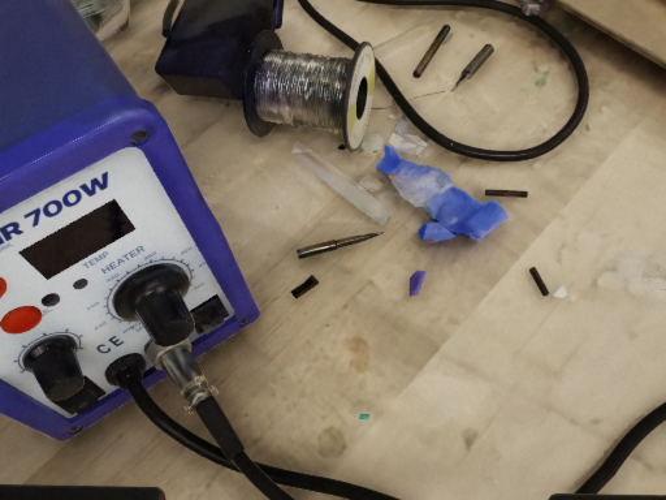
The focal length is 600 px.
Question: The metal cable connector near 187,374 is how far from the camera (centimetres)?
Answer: 23.0 cm

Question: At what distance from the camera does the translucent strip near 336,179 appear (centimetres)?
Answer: 31.3 cm

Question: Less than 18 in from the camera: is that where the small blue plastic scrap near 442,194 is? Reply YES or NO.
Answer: YES

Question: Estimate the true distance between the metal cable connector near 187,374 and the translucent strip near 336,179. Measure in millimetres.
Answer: 132 mm

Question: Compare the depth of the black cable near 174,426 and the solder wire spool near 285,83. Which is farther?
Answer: the solder wire spool

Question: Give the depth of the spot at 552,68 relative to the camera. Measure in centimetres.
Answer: 34.5 cm

